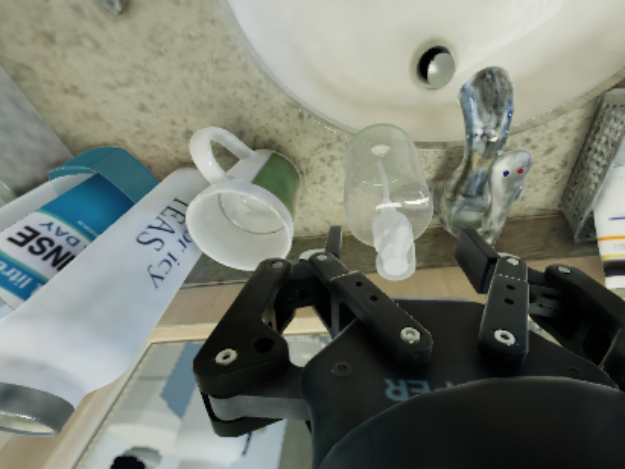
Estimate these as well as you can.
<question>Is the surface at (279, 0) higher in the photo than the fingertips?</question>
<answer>Yes.</answer>
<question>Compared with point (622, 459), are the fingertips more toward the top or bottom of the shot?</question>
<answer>Top.</answer>
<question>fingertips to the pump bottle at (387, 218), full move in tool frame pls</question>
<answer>4 mm left, then 2 mm up, then 27 mm forward.</answer>
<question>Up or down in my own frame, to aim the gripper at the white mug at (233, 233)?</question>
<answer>Down.</answer>
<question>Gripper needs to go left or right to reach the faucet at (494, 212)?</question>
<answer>Right.</answer>
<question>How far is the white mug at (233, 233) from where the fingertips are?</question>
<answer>Approximately 195 mm.</answer>
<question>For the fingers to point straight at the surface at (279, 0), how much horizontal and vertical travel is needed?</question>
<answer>108 mm left, then 175 mm up.</answer>
